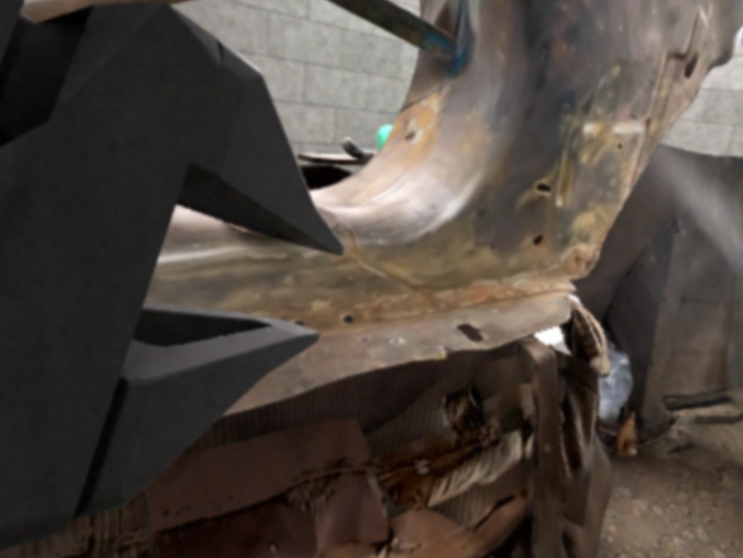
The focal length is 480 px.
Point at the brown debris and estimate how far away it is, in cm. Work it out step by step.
Pixel: (481, 461)
Endpoints: (451, 424), (482, 484)
Apparent span = √((482 − 451)² + (484 − 424)²) = 68 px
Physical span ≈ 7.7 cm
Distance = focal length × physical span ÷ apparent span = 480 × 7.7 ÷ 68 = 54.4 cm
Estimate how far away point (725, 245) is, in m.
1.063
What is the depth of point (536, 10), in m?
0.396
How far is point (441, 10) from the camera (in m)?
0.445
